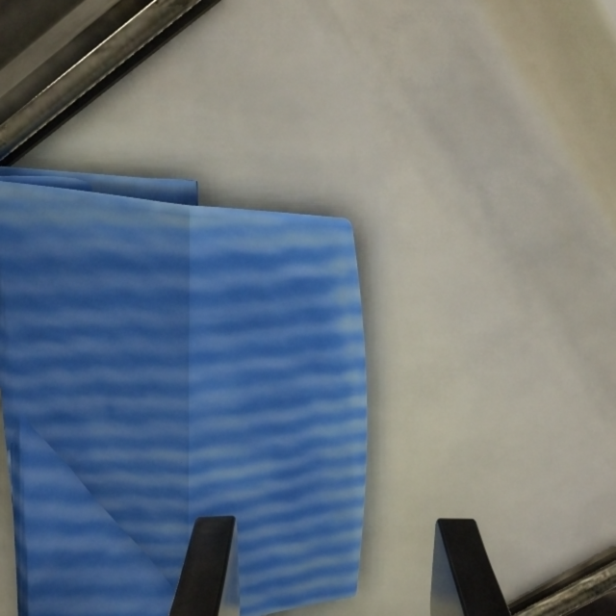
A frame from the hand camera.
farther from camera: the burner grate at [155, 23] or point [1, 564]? point [1, 564]
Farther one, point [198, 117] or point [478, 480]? point [478, 480]
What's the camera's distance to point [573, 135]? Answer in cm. 15.6
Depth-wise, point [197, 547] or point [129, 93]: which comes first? point [197, 547]
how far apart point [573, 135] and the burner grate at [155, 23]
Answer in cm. 9.1
